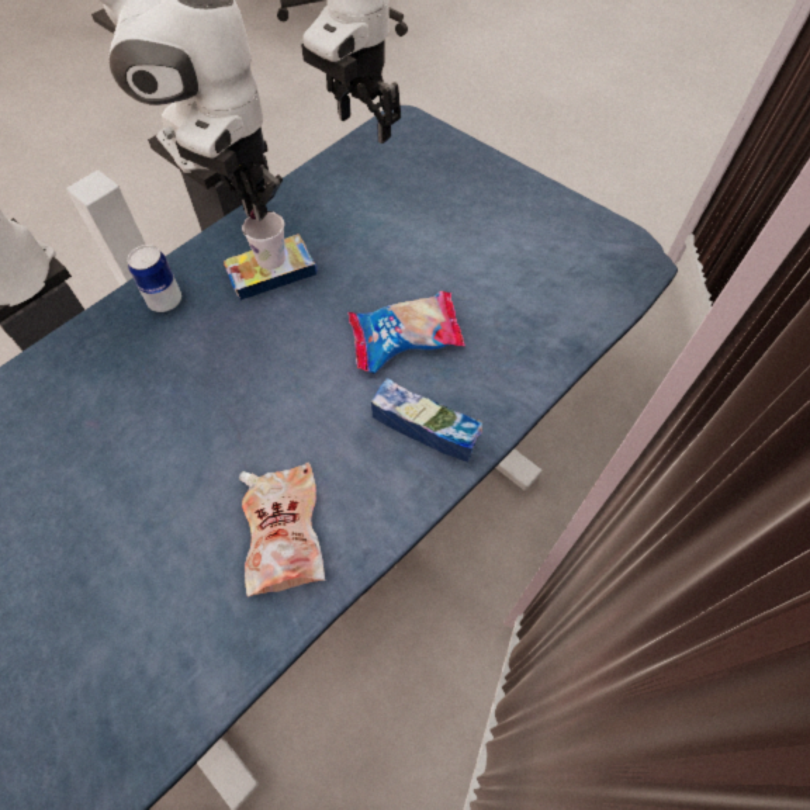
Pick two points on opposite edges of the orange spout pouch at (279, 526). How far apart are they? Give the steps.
True size ~ 17.7 cm
Opposite edges: (273, 472), (286, 588)
Size in the image = sqrt((286 - 273)**2 + (588 - 472)**2) = 117 px
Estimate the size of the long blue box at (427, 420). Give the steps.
True size ~ 17.2 cm
Opposite edges: (374, 397), (475, 442)
Size in the image = sqrt((475 - 374)**2 + (442 - 397)**2) = 111 px
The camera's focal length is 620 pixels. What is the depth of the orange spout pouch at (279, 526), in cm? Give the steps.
Distance from the camera = focal length * true size / size in the image = 620 * 17.7 / 117 = 93.8 cm
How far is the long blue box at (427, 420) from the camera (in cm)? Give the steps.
Distance from the camera = focal length * true size / size in the image = 620 * 17.2 / 111 = 96.1 cm
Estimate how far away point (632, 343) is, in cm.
193.0
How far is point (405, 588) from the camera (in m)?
1.569
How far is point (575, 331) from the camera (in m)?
1.072
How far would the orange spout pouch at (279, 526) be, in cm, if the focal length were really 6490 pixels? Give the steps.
Distance from the camera = focal length * true size / size in the image = 6490 * 17.7 / 117 = 981.8 cm
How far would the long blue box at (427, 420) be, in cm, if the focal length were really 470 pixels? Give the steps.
Distance from the camera = focal length * true size / size in the image = 470 * 17.2 / 111 = 72.8 cm
